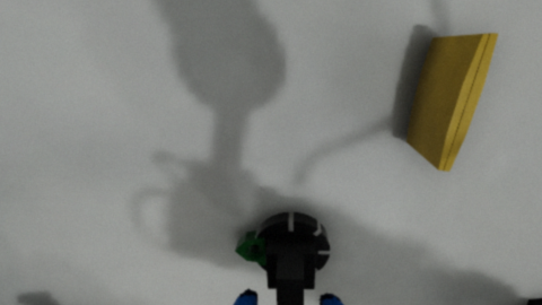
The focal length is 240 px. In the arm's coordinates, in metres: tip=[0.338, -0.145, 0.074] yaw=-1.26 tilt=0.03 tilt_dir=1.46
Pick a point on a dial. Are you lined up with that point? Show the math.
Dial: at (296, 255)
Spot straight below the gripper: (288, 276)
Offset right in the image ≈ 0.004 m
Offset up in the image ≈ 0.015 m
Image right, in the arm's axes = (cos(yaw), sin(yaw)) = (cos(-1.26), sin(-1.26)) = (0.306, -0.952)
Image up, in the arm's axes = (-sin(yaw), cos(yaw)) = (0.952, 0.306)
Move = offset right × image right + offset up × image up = 0.004 × (0.306, -0.952) + 0.015 × (0.952, 0.306) = (0.016, 0.001) m
New position = tip + move = (0.338, -0.145) + (0.016, 0.001) = (0.354, -0.144) m
Distance to move = √(0.016² + 0.001²) = 0.016 m
Lined up (within 0.02 m)? 0.016 < 0.02, so yes
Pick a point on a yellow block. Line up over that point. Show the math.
Yellow block: at (457, 80)
Spot straight below the gripper: (288, 276)
Offset right in the image ≈ 0.053 m
Offset up in the image ≈ 0.094 m
Image right, in the arm's axes = (cos(yaw), sin(yaw)) = (cos(-1.26), sin(-1.26)) = (0.306, -0.952)
Image up, in the arm's axes = (-sin(yaw), cos(yaw)) = (0.952, 0.306)
Move = offset right × image right + offset up × image up = 0.053 × (0.306, -0.952) + 0.094 × (0.952, 0.306) = (0.106, -0.022) m
New position = tip + move = (0.338, -0.145) + (0.106, -0.022) = (0.444, -0.167) m
Distance to move = √(0.106² + (-0.022)²) = 0.108 m
Lined up to begin with (within 0.02 m)? 0.108 ≥ 0.02, so no
